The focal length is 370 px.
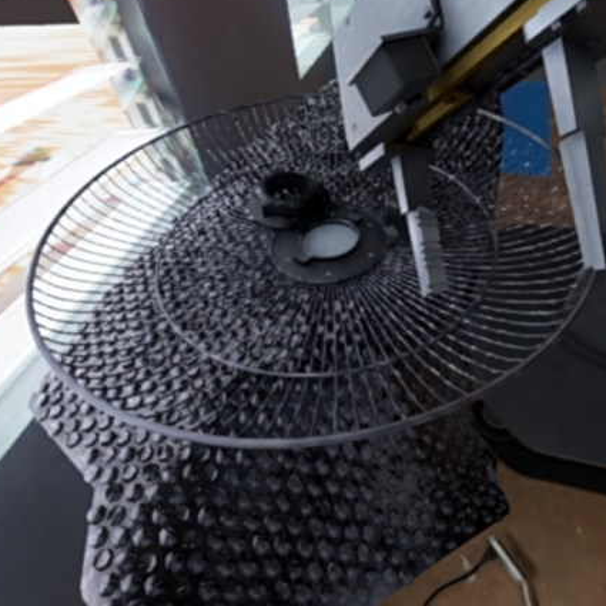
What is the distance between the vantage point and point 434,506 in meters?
0.300

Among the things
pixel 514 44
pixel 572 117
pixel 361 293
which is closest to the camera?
pixel 572 117

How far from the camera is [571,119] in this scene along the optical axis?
0.325ft

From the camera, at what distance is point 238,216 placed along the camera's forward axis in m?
0.410

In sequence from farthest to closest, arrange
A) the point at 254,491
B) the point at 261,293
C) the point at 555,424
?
1. the point at 555,424
2. the point at 261,293
3. the point at 254,491

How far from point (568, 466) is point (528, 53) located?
752 millimetres

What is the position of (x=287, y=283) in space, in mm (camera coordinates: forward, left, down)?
(339, 9, -22)

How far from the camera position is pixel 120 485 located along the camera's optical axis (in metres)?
0.266

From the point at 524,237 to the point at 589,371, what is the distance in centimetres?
38.0

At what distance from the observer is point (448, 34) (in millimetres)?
126

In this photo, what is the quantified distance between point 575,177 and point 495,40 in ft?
0.186

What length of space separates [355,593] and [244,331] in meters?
0.199

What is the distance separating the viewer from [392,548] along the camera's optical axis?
286mm

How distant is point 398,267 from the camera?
1.031 feet

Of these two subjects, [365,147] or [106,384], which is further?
[106,384]

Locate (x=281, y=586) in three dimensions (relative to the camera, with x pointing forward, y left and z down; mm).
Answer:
(260, 8, 173)

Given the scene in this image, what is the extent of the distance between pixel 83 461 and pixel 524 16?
0.336 metres

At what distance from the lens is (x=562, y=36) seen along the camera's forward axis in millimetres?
97

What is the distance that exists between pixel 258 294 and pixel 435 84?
0.227 metres

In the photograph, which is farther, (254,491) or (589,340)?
(589,340)

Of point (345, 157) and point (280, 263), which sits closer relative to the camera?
point (280, 263)

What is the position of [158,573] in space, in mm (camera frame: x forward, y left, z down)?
(245, 75, 147)

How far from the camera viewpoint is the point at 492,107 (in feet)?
1.901
